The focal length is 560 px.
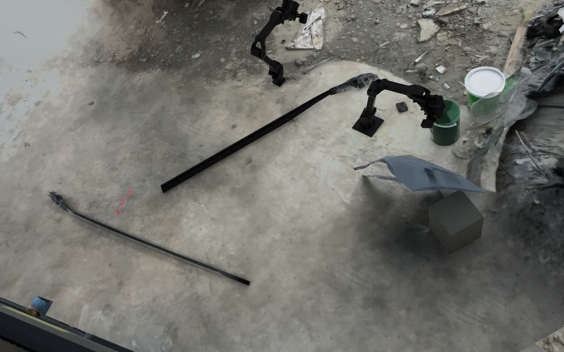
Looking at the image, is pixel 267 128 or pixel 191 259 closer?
pixel 191 259

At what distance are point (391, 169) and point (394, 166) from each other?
0.023m

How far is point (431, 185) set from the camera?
2.669 m

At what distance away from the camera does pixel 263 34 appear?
331.8 cm

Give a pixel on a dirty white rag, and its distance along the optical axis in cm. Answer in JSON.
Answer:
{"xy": [314, 35], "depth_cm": 388.5}

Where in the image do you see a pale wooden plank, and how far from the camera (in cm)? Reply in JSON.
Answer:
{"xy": [515, 54], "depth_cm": 335.8}

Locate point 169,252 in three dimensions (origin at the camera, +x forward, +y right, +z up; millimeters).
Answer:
(3228, -650, -444)

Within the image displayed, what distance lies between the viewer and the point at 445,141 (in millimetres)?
3150

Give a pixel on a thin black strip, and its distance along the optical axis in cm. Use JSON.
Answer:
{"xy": [135, 239], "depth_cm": 332.8}

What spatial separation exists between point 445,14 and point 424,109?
1161mm

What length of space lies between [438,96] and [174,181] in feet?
5.384

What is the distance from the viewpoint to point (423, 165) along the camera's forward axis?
2802mm

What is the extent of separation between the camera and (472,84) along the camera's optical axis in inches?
124.54

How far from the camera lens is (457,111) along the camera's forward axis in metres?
3.108

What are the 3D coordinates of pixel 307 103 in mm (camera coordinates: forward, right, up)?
(3502, 162, 454)

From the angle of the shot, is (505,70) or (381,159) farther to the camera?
(505,70)

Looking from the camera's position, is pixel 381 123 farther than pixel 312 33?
No

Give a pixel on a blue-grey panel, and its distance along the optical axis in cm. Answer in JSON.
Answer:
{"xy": [415, 168], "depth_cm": 274.5}

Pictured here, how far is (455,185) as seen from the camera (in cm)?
270.2

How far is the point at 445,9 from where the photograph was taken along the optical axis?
12.366 feet

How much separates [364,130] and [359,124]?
4.9 centimetres
